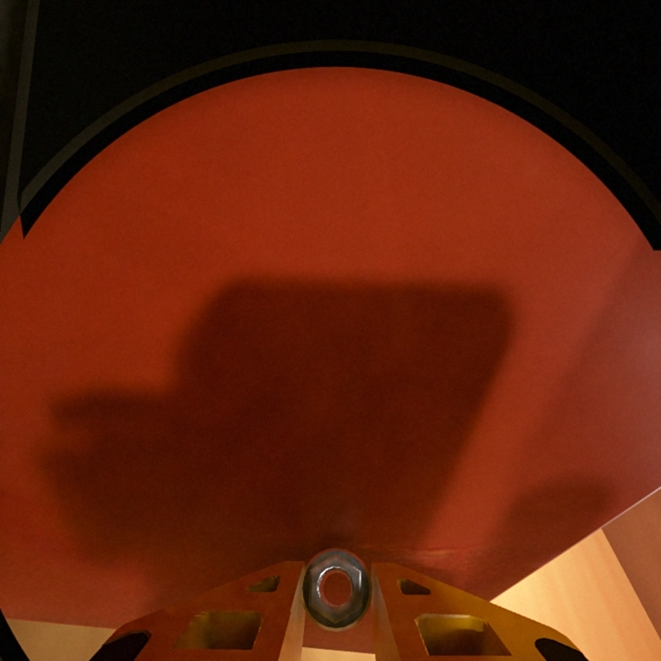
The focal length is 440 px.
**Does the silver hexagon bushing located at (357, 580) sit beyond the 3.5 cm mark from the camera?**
yes

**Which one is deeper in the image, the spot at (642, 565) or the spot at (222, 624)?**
the spot at (642, 565)

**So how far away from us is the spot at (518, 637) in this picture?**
6.4 cm

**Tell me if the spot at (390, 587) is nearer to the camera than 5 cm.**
no

